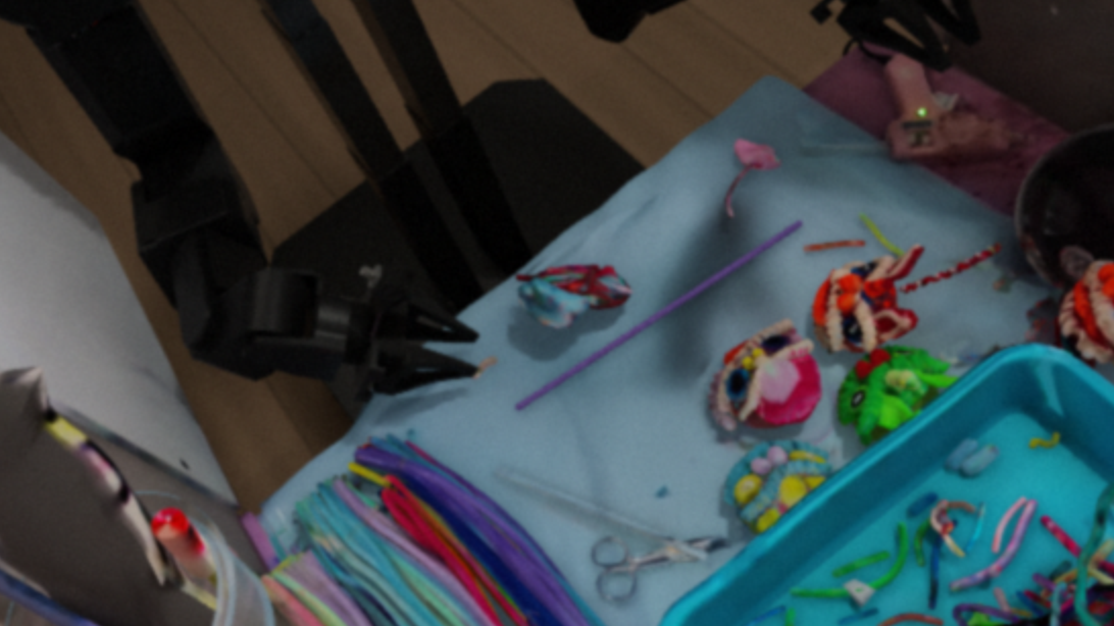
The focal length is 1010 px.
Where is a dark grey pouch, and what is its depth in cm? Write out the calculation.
Position in the image: (47, 474)
Edges: (20, 572), (131, 489)
Size in pixels = sqrt((131 - 20)^2 + (572 - 489)^2) = 139 px
Real size: about 5.6 cm
Depth = focal length * real size / size in pixels = 1010 * 5.6 / 139 = 40.7 cm
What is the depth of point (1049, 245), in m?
0.821
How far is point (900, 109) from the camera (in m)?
0.915
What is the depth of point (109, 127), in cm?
90.1
